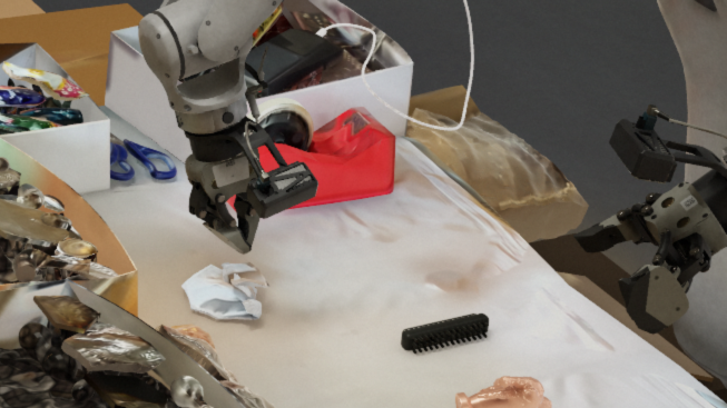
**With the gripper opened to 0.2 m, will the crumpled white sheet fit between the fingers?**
yes

